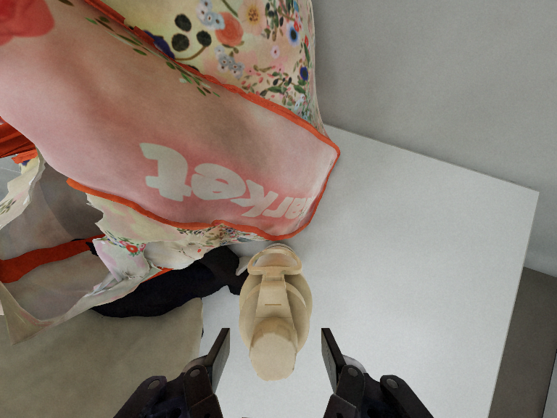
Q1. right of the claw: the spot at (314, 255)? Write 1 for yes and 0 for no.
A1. 1

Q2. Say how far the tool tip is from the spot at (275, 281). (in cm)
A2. 4.2 centimetres

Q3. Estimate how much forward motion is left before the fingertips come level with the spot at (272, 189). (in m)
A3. 0.037 metres

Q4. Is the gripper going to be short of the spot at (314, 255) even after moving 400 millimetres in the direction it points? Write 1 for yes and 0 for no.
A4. 0

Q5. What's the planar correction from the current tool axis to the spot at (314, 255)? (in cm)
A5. right 8.8 centimetres, up 1.7 centimetres

